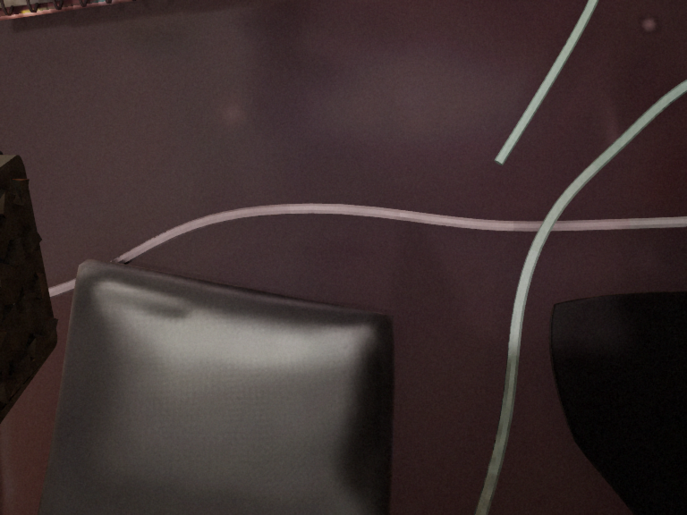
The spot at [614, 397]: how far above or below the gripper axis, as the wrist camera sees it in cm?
Estimate: 10.2cm down.
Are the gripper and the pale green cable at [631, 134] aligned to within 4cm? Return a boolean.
False
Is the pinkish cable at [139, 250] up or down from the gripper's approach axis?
Shift down.
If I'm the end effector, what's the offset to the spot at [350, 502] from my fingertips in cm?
I'd say 1.0cm left, 12.0cm down and 8.9cm forward.
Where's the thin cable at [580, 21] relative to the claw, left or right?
Right, as far as I can tell.
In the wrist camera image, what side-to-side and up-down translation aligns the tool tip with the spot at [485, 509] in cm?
Move the gripper 2.8cm right and 11.9cm down.
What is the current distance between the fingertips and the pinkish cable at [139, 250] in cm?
I'd put it at 18.9cm.
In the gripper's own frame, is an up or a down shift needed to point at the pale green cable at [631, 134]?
It's down.
